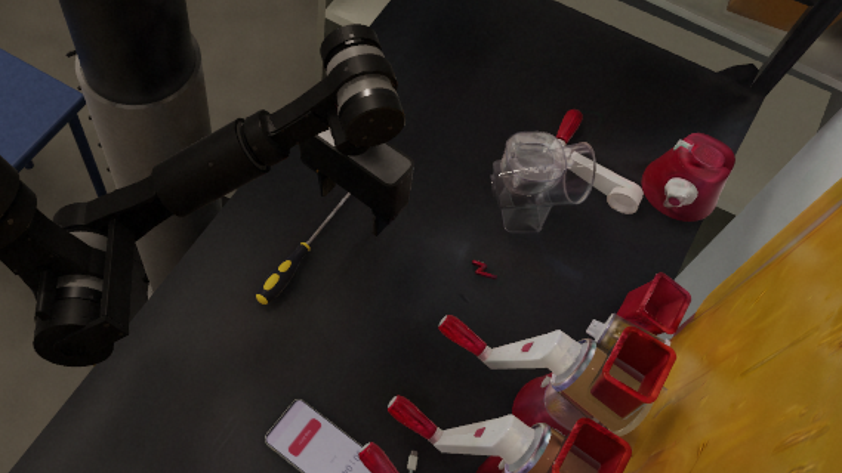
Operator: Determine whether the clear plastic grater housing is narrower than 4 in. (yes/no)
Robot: no
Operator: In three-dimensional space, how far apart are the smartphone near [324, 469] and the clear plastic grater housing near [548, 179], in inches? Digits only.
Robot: 18.0
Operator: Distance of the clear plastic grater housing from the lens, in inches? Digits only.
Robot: 39.6
